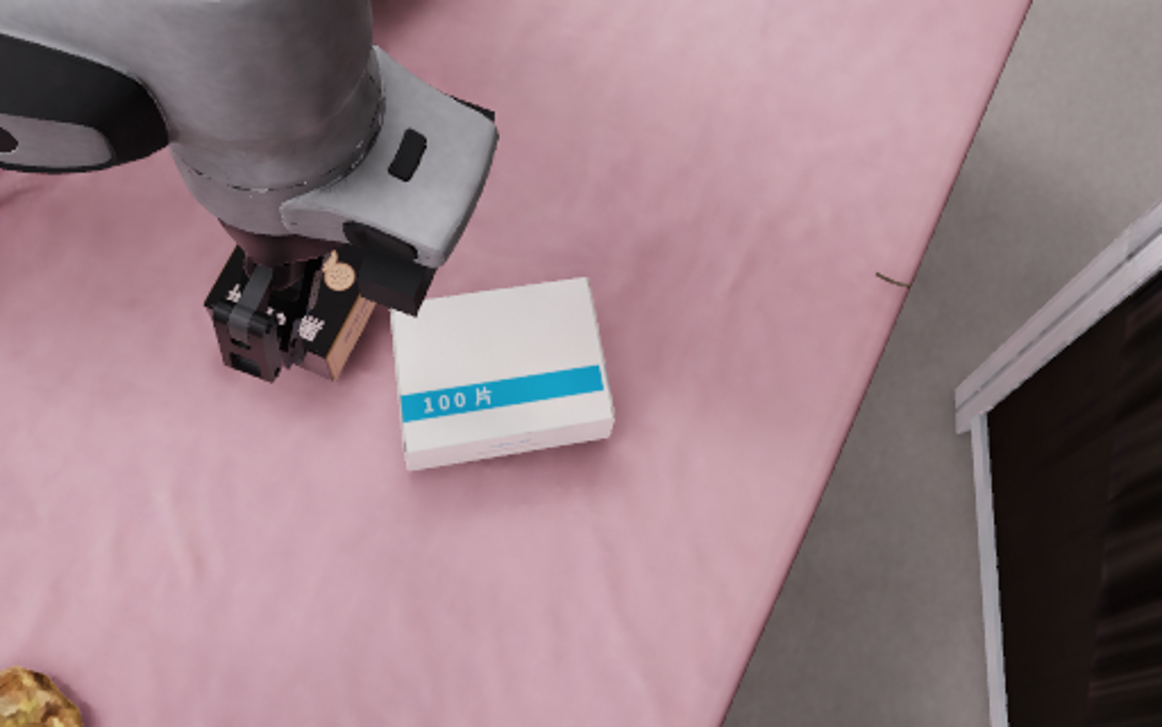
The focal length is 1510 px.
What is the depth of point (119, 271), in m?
0.971
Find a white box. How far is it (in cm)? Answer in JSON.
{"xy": [554, 380], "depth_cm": 91.6}
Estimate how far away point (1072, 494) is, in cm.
140.5
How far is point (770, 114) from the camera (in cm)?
102.9
